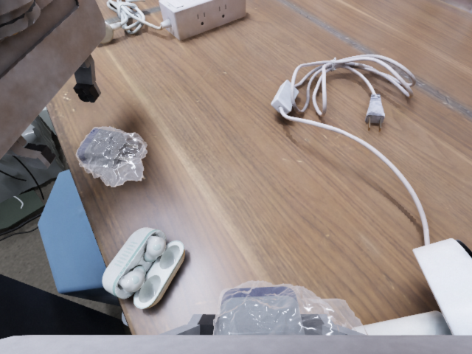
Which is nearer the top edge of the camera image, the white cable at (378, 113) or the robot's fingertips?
The white cable at (378, 113).
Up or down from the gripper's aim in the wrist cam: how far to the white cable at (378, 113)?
Up 18.5 cm.
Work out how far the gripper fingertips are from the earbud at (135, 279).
Roughly 11.7 cm.
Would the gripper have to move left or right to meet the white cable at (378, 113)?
Right.
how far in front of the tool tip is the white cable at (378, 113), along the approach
Roughly 17.3 cm.
